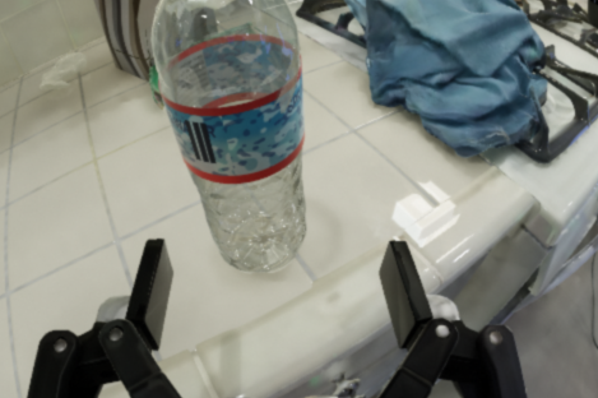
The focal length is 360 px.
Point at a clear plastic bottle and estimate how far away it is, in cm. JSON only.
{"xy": [245, 55], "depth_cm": 11.7}
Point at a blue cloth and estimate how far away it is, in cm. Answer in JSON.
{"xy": [448, 84], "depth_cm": 30.7}
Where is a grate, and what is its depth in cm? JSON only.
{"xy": [315, 4], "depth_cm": 53.6}
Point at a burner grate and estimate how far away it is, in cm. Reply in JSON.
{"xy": [539, 18], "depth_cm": 49.1}
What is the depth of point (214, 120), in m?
0.133
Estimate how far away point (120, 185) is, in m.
0.304
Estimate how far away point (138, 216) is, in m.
0.279
